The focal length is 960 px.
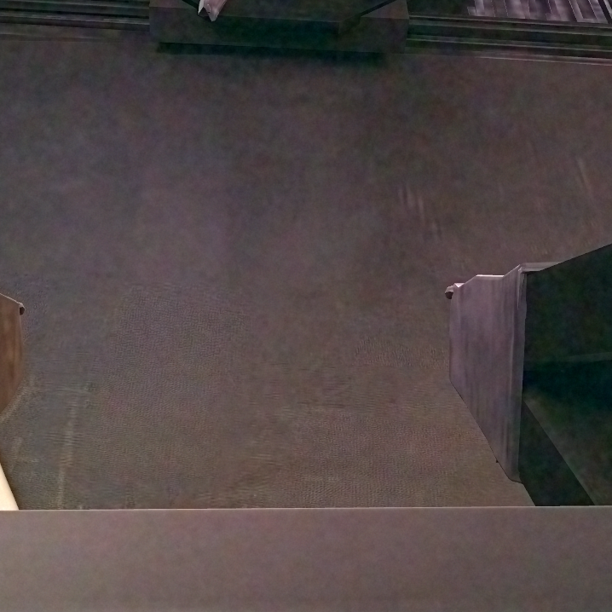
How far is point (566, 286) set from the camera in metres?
0.097

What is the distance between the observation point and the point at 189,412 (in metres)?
0.464

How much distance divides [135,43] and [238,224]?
0.224 meters

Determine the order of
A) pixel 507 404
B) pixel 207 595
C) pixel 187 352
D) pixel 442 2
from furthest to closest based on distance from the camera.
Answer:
pixel 442 2, pixel 187 352, pixel 507 404, pixel 207 595

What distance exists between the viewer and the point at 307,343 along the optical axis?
502 mm

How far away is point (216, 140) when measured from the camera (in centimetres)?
62.5

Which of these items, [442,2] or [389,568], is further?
[442,2]

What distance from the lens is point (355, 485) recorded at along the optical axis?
0.442 m

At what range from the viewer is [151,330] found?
50.0 cm

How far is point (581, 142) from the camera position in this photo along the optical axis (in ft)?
2.137

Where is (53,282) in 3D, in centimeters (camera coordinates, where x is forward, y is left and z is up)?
(52.0, 13.8, 1.3)

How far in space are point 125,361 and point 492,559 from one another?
0.462 meters

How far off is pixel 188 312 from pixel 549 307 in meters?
0.420

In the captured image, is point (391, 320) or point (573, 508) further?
point (391, 320)

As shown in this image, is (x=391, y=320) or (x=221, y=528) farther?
(x=391, y=320)

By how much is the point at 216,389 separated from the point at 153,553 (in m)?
0.446

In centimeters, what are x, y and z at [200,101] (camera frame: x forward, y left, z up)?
(65.6, 7.3, 14.1)

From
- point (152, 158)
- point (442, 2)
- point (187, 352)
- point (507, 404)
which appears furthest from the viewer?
point (442, 2)

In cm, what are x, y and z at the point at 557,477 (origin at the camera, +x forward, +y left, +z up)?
(10.1, -2.6, -1.8)

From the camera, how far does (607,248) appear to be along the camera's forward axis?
87 mm

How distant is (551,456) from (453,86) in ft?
2.034

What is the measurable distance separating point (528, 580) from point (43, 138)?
62.0cm

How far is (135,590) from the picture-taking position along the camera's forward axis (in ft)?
0.100
